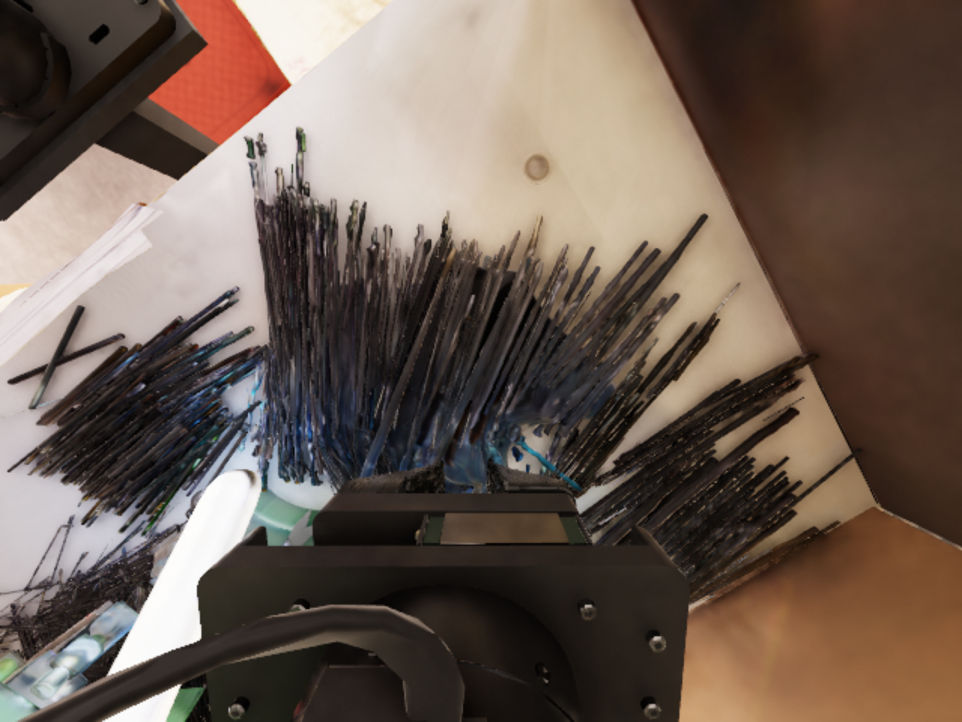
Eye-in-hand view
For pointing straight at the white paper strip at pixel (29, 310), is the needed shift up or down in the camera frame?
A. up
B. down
A.
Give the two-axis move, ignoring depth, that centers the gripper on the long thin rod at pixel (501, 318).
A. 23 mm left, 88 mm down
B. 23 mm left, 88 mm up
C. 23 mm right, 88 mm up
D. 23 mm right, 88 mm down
C.
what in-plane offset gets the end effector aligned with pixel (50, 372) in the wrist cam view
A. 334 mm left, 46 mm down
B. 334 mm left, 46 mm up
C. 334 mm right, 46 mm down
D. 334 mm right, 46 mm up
B.
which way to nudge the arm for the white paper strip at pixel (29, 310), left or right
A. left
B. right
A.
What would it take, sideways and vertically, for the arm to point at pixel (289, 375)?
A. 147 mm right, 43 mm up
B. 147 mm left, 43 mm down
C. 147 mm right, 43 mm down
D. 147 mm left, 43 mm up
D.
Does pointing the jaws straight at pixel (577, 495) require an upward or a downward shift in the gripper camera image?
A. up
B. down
B.
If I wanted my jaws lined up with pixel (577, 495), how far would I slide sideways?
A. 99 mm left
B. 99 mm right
B.
